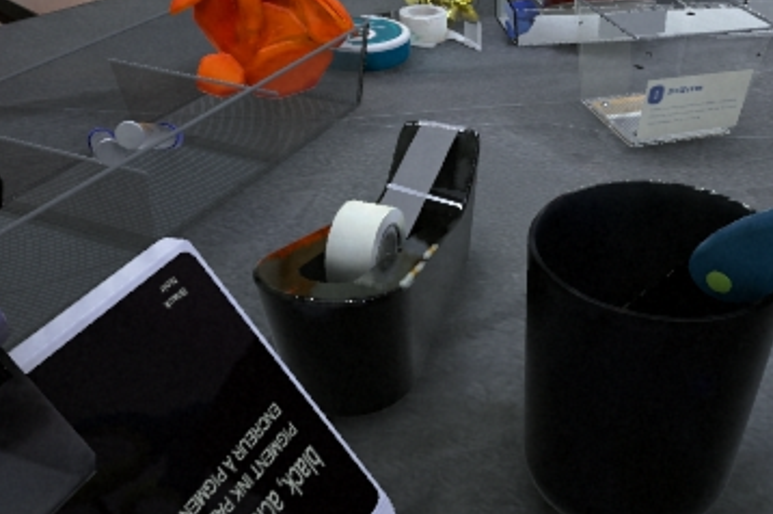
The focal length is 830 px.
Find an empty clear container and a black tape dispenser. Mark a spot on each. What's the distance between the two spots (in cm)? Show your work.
Empty clear container: at (651, 87), depth ≈ 51.6 cm
Black tape dispenser: at (318, 320), depth ≈ 29.9 cm
Difference in the image plane ≈ 21.5 cm
Depth difference = 51.6 - 29.9 = 21.7 cm
Total distance = √(difference in the image plane² + depth difference²) = √(21.5² + 21.7²) = 30.5 cm
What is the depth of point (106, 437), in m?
0.204
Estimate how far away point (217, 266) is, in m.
0.425
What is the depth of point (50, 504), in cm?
14.2
